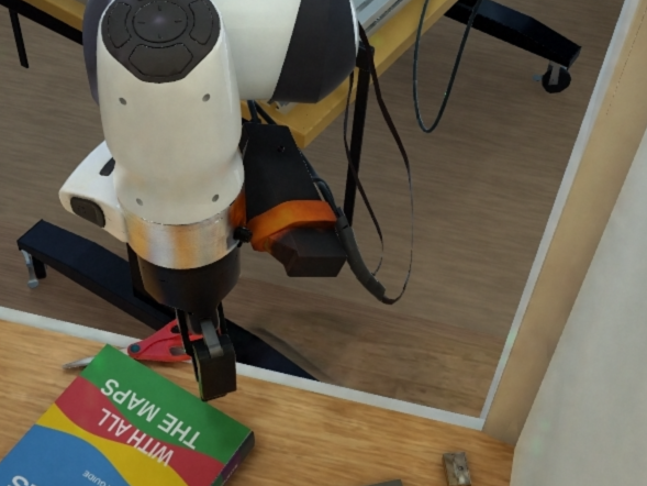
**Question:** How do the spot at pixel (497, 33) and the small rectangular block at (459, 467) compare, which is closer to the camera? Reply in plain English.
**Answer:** The small rectangular block at (459, 467) is closer to the camera.

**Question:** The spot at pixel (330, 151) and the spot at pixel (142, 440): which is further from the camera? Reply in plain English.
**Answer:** That would be the spot at pixel (330, 151).

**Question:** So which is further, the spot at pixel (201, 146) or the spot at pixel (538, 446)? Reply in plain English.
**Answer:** The spot at pixel (538, 446) lies farther out.

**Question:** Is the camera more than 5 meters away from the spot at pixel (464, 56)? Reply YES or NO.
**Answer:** NO

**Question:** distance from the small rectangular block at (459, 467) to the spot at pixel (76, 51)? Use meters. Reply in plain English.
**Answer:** About 1.76 meters.

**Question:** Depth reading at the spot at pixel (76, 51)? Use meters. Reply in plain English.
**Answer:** Close to 2.34 meters.

